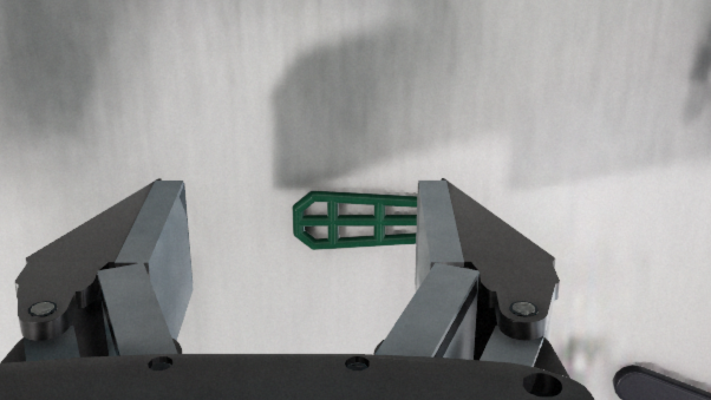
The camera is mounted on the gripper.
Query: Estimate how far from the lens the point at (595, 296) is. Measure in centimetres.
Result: 24.8 cm
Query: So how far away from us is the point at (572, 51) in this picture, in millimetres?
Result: 218 mm
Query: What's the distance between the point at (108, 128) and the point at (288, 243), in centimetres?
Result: 5.5 cm
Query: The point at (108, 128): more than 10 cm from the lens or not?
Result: yes
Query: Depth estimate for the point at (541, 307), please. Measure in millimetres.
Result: 149 mm
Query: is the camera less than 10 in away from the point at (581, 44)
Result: yes
